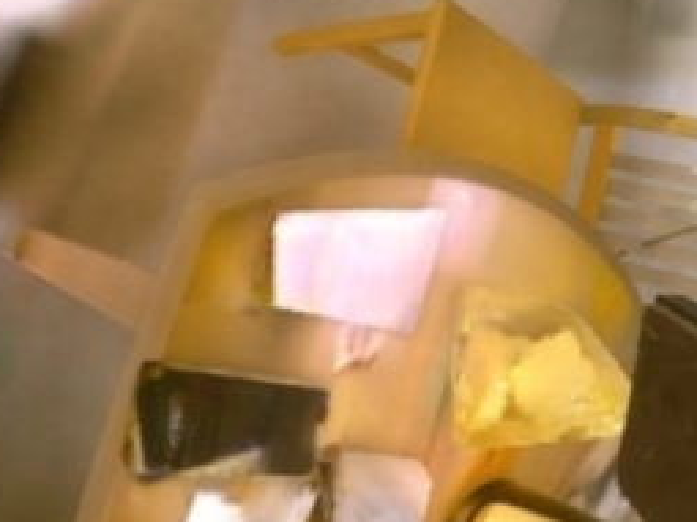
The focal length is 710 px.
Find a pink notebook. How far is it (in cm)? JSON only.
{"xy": [384, 288], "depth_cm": 53.7}
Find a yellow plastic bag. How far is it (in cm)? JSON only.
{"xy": [498, 367], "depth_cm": 50.6}
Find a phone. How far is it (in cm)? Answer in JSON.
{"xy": [228, 408], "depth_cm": 47.0}
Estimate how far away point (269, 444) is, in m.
0.498
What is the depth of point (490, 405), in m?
0.513
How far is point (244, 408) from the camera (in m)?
0.479
